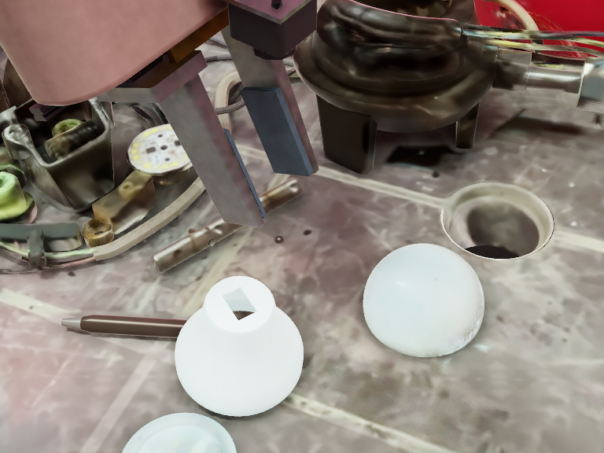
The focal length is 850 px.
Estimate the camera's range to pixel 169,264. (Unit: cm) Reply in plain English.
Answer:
Its depth is about 43.3 centimeters.
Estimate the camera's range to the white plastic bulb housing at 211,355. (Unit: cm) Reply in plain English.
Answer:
Its depth is about 35.9 centimeters.
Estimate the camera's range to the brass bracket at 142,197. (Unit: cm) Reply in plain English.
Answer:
Its depth is about 46.0 centimeters.
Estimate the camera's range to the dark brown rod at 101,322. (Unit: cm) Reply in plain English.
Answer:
Its depth is about 40.6 centimeters.
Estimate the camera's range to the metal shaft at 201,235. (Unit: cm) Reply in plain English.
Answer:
Its depth is about 44.1 centimeters.
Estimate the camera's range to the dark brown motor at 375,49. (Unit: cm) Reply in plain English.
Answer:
Its depth is about 42.7 centimeters.
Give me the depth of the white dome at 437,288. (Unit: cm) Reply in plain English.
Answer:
Its depth is about 38.1 centimeters.
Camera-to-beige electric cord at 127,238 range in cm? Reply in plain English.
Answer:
I'd say 44.6 centimeters.
